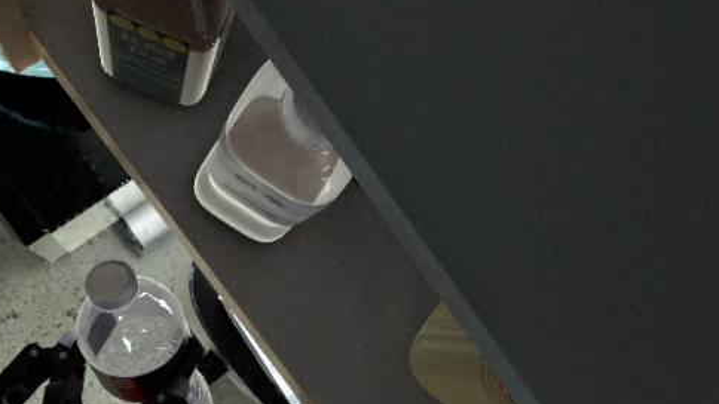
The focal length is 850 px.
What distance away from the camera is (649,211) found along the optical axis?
20.5 cm

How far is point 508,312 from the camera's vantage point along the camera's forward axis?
0.632 ft

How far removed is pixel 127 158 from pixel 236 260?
0.297 ft

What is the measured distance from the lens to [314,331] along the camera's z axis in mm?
528

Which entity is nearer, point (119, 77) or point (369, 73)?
point (369, 73)

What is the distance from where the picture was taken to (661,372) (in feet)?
0.658

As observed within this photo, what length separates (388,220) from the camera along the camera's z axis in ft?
0.660

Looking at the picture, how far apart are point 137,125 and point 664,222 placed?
37.9 centimetres

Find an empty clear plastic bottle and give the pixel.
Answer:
(141, 334)

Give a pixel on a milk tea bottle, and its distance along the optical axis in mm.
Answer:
[266, 187], 379 mm

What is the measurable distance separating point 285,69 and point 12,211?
72.7 centimetres

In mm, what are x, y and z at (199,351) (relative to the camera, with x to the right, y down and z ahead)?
(-102, 95, 528)

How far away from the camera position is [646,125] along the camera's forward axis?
20.7cm

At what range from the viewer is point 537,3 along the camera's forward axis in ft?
0.670

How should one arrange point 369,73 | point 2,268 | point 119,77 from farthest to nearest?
point 2,268
point 119,77
point 369,73

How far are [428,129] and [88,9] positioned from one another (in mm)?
385

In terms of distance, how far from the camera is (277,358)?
1.720 feet

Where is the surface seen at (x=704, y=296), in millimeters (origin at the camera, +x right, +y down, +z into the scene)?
(83, 23, 206)

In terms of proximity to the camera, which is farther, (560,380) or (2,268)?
(2,268)
